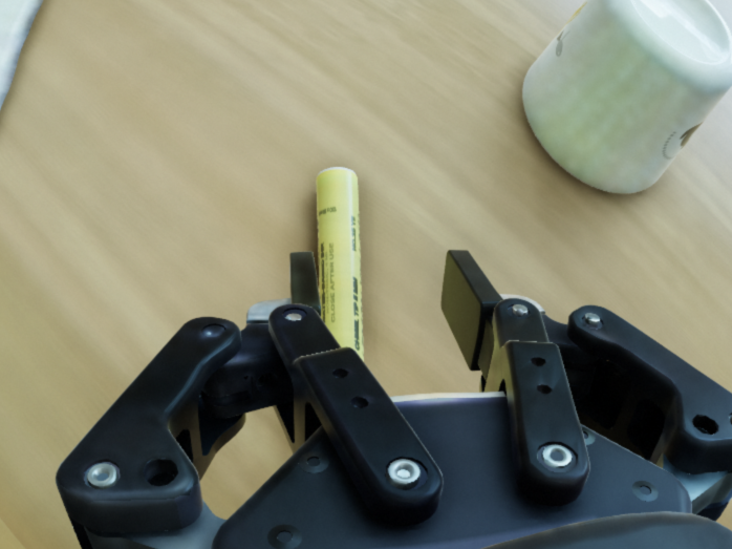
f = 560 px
gripper-frame in-plane end effector move to the white cup (millimeters; count right and up as positive)	[+127, +63]
end effector line-up move for the point at 497,193 (millimeters; use signs: + is right and up)	[+73, +1]
the point at 117,354 relative to gripper (millimeters; count right and up and forward as positive)	[-100, -50, +31]
the point at 546,269 left-right relation to gripper	right
